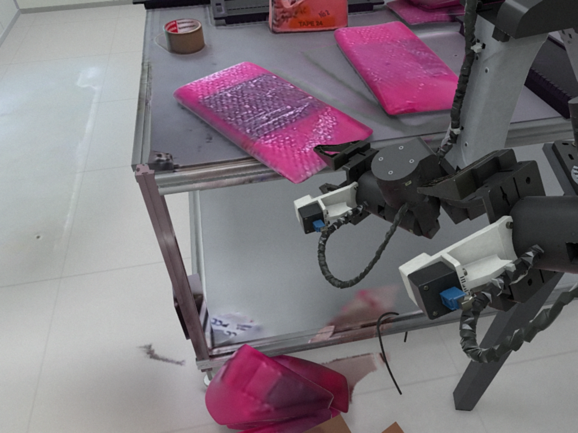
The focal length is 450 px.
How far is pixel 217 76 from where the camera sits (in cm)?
89.3

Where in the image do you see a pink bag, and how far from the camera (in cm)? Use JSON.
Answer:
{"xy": [246, 397], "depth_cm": 114.4}

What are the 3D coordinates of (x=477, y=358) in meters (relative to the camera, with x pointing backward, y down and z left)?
(-0.260, 0.083, -0.110)

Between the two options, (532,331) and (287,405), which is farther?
(287,405)

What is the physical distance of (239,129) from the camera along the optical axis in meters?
0.76

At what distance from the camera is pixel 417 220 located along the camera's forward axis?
0.56 meters

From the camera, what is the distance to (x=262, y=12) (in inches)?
45.77

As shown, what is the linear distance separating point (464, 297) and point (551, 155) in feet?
1.81

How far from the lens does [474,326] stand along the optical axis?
0.29 meters

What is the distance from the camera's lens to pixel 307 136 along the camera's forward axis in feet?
2.46

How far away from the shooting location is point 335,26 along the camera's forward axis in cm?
112.4

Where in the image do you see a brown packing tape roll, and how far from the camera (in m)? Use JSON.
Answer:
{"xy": [176, 31], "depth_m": 1.087}

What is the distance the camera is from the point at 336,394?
116.3 centimetres

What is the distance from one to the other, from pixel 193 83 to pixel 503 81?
599mm

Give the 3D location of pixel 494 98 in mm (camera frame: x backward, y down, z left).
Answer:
(-466, -124, -214)

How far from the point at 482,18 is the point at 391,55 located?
53.7cm

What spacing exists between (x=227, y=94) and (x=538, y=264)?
649mm

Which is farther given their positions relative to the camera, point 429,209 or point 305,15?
point 305,15

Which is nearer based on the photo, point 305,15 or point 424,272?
point 424,272
